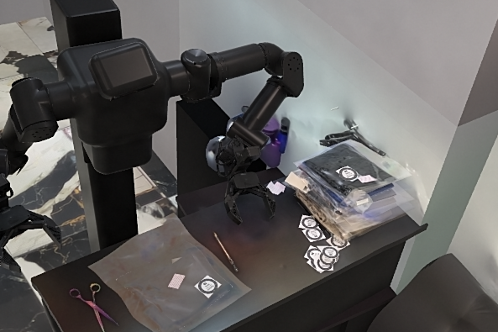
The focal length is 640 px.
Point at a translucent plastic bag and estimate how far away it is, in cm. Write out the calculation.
Pixel: (159, 277)
Edges: (131, 313), (204, 246)
Span in the image = sqrt((204 - 131)^2 + (313 - 246)^2) = 99 px
Actual span ≈ 28.1 cm
Distance = focal length * actual span / span in the image = 640 * 28.1 / 99 = 181.7 cm
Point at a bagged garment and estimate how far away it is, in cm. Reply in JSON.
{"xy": [348, 164], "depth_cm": 198.1}
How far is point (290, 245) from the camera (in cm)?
188.8
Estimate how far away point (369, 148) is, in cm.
205.0
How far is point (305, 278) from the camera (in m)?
1.806
